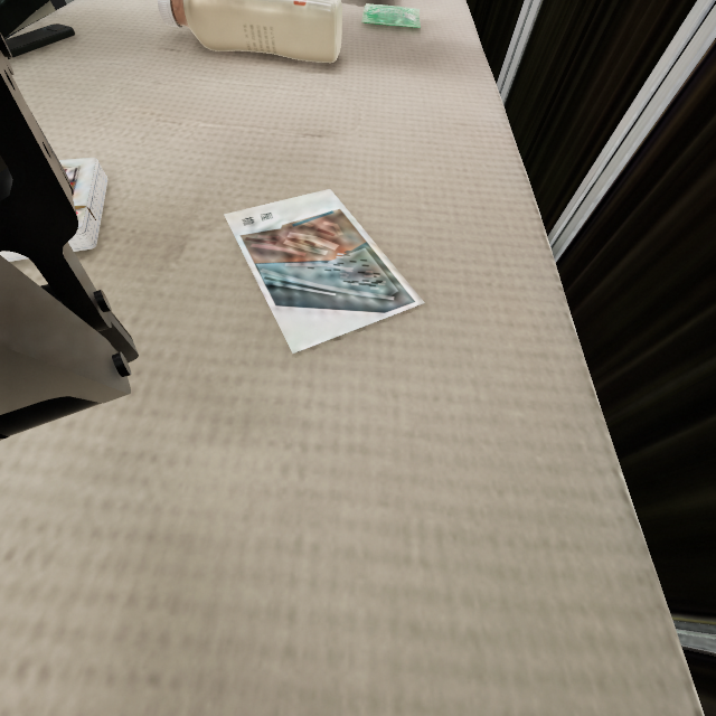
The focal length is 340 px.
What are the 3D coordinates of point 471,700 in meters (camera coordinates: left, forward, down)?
(-0.042, 0.125, 0.126)

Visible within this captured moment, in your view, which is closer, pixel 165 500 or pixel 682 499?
pixel 165 500

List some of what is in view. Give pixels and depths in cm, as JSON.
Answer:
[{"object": "green packet", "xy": [396, 19], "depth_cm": 52.4}, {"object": "picture card", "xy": [316, 232], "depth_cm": 25.6}]

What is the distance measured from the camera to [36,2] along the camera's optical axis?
0.39 meters

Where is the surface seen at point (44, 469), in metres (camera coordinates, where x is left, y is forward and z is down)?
(0.146, 0.159, 0.052)

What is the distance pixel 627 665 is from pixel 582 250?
619mm

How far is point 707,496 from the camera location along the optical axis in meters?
0.50

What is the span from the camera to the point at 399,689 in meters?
0.13

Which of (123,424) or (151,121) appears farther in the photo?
(151,121)

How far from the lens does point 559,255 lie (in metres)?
0.63

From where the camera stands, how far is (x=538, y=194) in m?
0.72

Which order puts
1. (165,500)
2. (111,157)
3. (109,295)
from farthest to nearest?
(111,157)
(109,295)
(165,500)

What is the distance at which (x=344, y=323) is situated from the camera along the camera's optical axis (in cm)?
21.2

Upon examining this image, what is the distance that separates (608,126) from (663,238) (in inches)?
8.05

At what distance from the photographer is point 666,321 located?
49.4 centimetres

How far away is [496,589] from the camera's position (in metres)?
0.14

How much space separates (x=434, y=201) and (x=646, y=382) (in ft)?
1.64

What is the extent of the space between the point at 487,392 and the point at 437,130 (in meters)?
0.30
